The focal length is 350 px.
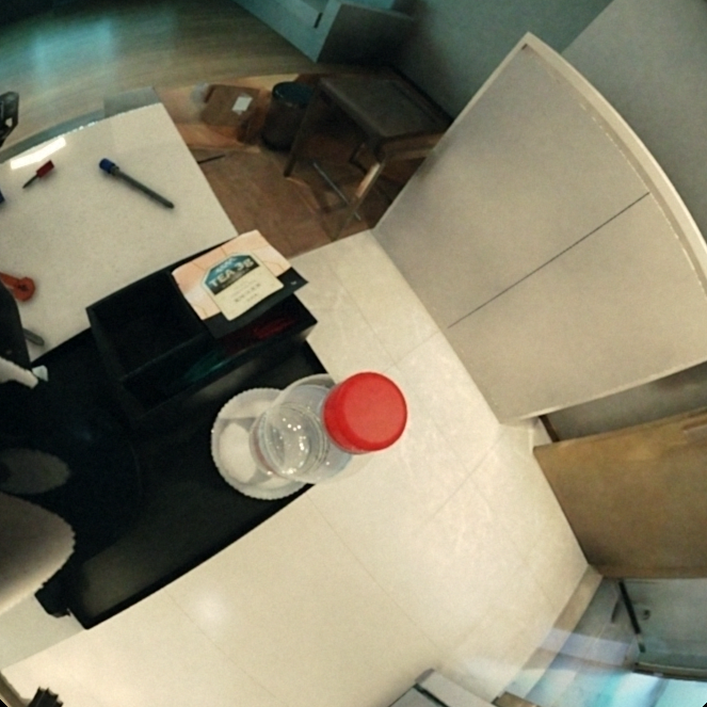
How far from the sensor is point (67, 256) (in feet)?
0.936

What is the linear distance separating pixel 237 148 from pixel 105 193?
1459 millimetres

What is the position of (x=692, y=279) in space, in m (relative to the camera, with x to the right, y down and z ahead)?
(0.964, -0.203, 0.626)

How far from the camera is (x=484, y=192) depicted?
3.470ft

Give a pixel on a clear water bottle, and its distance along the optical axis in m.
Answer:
[300,444], 0.158 m

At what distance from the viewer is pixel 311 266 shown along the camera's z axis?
142.1 cm

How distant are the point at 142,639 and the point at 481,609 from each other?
4.554ft

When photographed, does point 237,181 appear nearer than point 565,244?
No

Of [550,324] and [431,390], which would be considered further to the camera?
[431,390]

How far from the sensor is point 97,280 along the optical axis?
11.61 inches

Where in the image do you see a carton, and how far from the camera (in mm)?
[233,111], 1388 mm

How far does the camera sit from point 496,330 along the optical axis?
131.8 cm

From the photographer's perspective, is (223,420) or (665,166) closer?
(223,420)

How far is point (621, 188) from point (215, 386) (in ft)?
3.568

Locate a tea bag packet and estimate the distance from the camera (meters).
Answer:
(230, 296), 0.264 meters

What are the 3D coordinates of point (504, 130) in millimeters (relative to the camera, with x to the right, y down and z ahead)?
(487, -713, 872)

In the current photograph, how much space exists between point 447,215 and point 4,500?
4.558 feet

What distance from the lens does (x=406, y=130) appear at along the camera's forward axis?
109.1 centimetres

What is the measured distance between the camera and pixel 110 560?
21.9 centimetres

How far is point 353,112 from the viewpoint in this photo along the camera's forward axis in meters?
1.015
